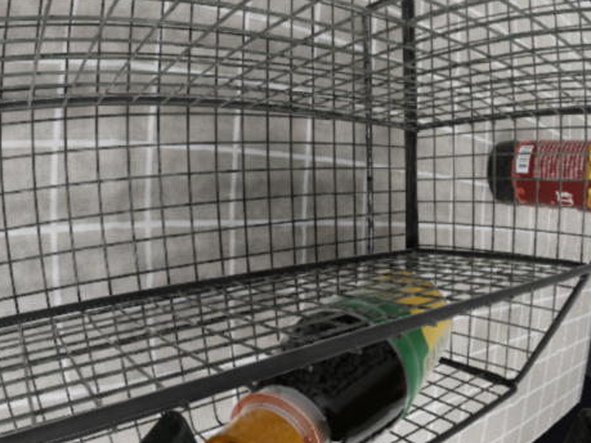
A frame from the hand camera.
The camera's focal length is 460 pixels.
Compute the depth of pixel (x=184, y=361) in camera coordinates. The camera is 23.3cm from pixel (x=184, y=361).
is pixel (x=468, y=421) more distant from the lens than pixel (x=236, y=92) No
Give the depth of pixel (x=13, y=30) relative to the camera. Depth: 17.7cm.
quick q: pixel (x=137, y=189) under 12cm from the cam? No
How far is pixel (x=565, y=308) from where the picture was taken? That's 18.5cm.
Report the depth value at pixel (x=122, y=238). About 21.1cm from the camera.
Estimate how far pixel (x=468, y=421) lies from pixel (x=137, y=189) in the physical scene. Looks like 18.9cm.
